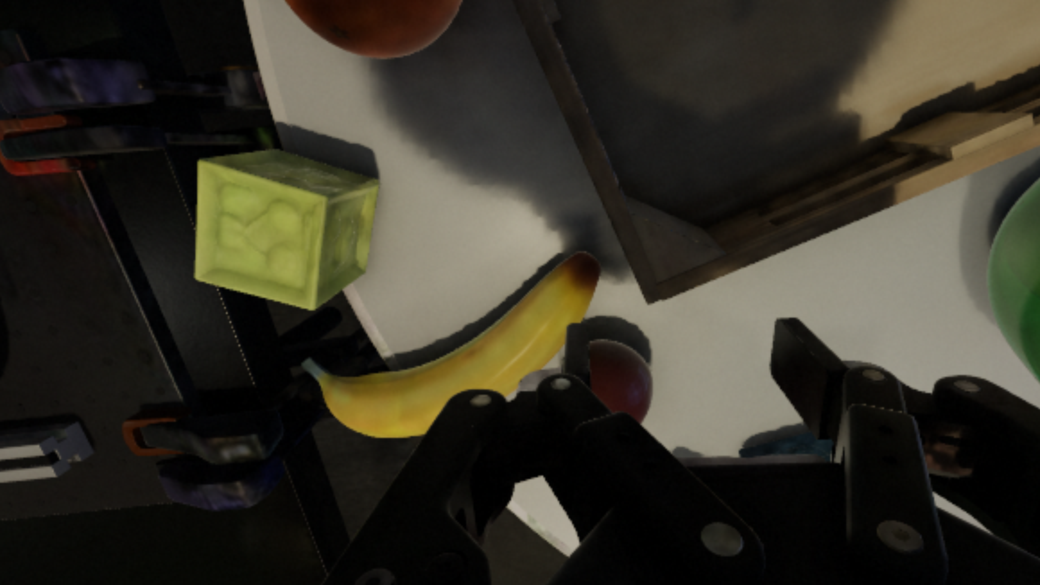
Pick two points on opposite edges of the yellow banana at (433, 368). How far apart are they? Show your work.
Real span ≈ 15.1 cm
Edges: (330, 409), (587, 308)
Span in the image = √((587 - 330)² + (409 - 308)²) = 276 px
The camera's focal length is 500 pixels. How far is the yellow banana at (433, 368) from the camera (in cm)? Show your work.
Distance from the camera = focal length × real span / span in the image = 500 × 15.1 / 276 = 27.4 cm
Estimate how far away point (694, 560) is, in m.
0.068
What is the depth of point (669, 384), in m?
0.294
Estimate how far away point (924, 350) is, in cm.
28.3
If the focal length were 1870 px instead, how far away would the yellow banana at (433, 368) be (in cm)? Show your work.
Distance from the camera = focal length × real span / span in the image = 1870 × 15.1 / 276 = 102.3 cm
